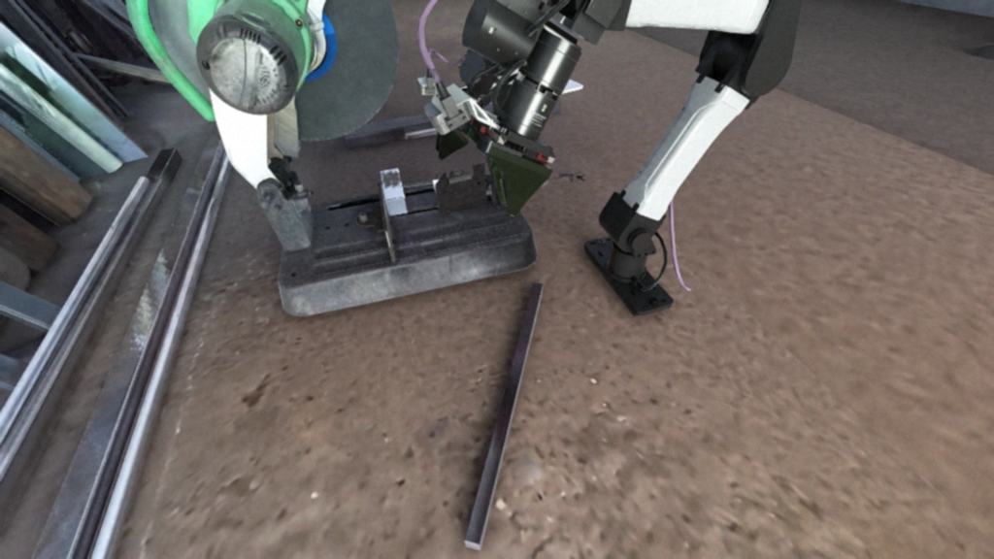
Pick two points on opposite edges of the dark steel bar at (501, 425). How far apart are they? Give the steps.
Real span ≈ 40.3 cm
Edges: (471, 548), (538, 283)
Span in pixels = √((538 − 471)² + (548 − 283)²) = 273 px
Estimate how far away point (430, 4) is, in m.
0.459
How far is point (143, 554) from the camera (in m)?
0.465
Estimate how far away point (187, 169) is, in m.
1.150
